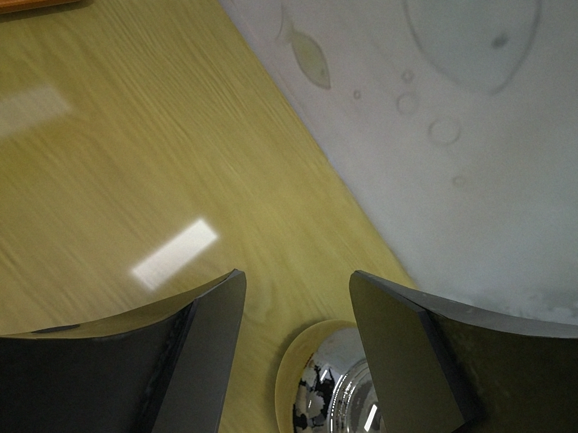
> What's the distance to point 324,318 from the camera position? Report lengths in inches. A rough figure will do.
Relative to the camera, point 324,318 sits at a depth of 11 in.
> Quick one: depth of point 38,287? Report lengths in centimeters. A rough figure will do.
The estimated depth of point 38,287 from the camera is 18 cm.
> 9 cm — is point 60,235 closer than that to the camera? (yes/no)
no
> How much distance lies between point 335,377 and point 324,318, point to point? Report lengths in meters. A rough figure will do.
Measured in 3D, the distance from point 335,377 to point 324,318 is 0.10 m.
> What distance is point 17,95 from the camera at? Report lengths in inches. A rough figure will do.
Point 17,95 has a depth from the camera of 8 in.
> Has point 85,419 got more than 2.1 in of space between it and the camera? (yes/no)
no
